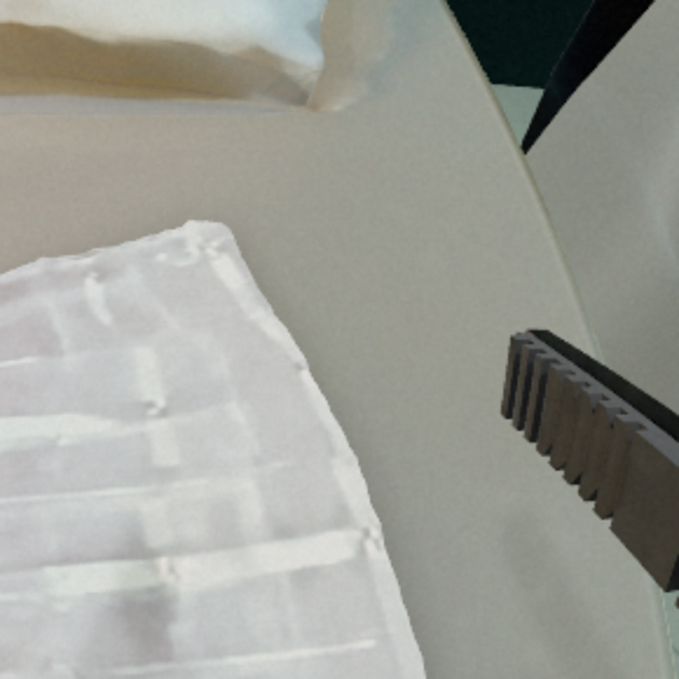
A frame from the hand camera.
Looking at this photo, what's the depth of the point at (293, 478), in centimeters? 18.5 centimeters
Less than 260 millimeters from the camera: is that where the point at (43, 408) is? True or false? true
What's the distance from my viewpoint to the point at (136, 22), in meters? 0.225 meters
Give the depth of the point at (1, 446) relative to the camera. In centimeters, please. 17.7 centimeters
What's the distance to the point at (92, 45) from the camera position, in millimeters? 236 millimeters
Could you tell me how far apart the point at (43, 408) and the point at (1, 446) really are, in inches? 0.6 inches
